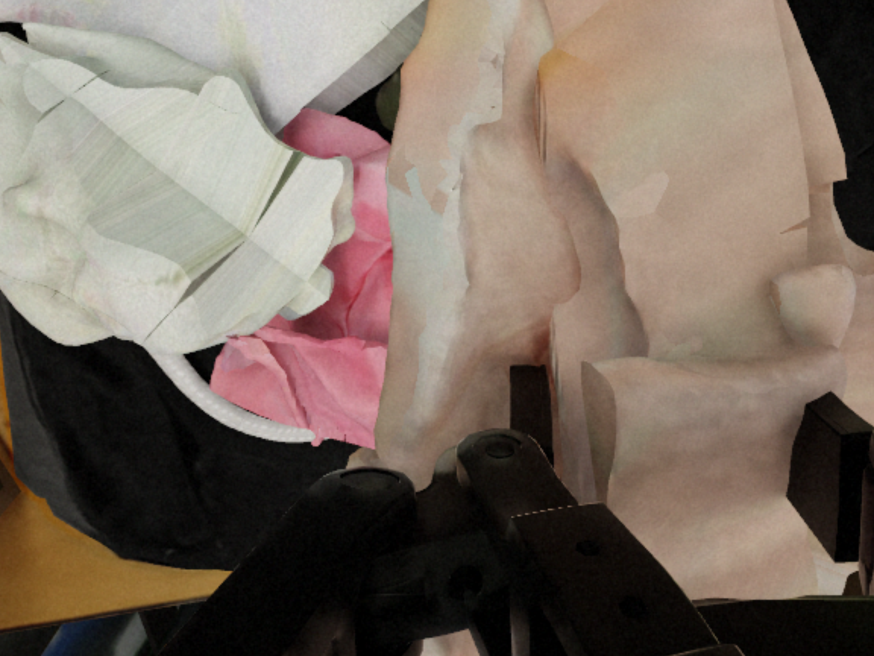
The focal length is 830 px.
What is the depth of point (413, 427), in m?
0.147
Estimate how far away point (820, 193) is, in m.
0.171
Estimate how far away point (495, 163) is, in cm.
14.7
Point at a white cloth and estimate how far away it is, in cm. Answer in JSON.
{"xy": [58, 170], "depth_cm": 30.1}
